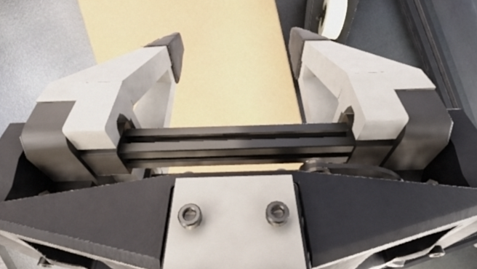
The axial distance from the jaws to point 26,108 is 157 millimeters.
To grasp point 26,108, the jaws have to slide left.
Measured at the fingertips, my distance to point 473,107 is 386 millimeters.
